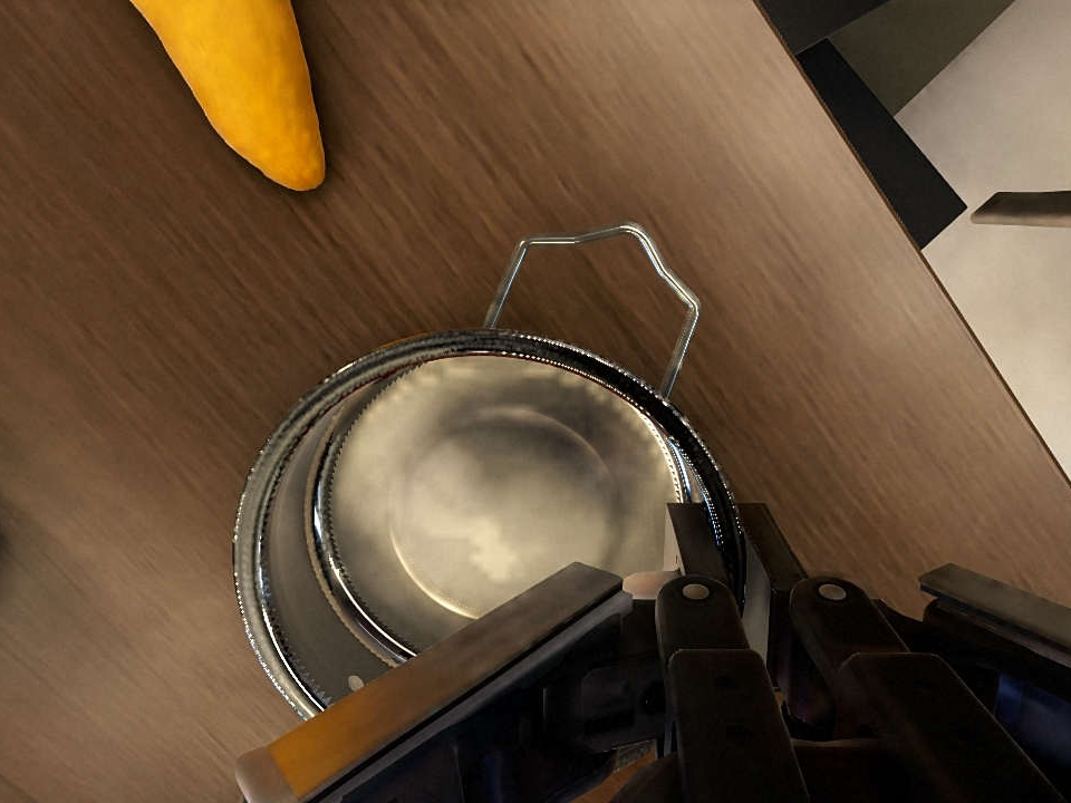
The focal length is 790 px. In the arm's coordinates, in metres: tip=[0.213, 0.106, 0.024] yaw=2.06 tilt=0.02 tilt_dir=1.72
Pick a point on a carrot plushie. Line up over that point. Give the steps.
Carrot plushie: at (244, 48)
Spot straight below the gripper: (683, 476)
Offset right in the picture ≈ -0.097 m
Offset up in the picture ≈ 0.099 m
Picture right, in the arm's axes = (cos(yaw), sin(yaw)) = (cos(2.06), sin(2.06)) = (-0.470, 0.883)
Picture up, in the arm's axes = (-sin(yaw), cos(yaw)) = (-0.883, -0.470)
Move = offset right · picture right + offset up · picture up = -0.097 · (-0.470, 0.883) + 0.099 · (-0.883, -0.470) = (-0.042, -0.132) m
New position = tip + move = (0.213, 0.106) + (-0.042, -0.132) = (0.171, -0.026) m
Length of the move = √((-0.042)² + (-0.132)²) = 0.139 m
Lined up to begin with (within 0.02 m)? 0.139 ≥ 0.02, so no
